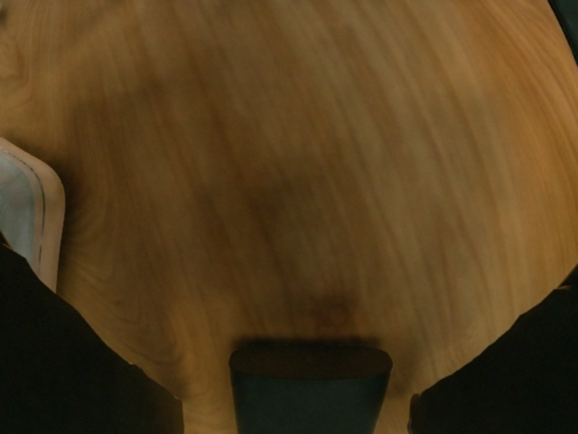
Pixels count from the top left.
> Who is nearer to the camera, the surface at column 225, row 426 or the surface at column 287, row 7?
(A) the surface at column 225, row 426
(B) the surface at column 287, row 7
B
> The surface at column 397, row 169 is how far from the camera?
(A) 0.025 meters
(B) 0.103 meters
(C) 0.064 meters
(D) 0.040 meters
C
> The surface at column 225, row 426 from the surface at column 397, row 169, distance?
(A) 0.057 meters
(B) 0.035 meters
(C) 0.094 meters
C
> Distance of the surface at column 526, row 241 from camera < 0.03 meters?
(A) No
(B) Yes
A
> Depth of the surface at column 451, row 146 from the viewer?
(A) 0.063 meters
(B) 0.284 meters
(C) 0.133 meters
A
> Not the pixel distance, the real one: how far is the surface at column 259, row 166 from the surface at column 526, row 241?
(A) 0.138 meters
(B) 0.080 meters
B
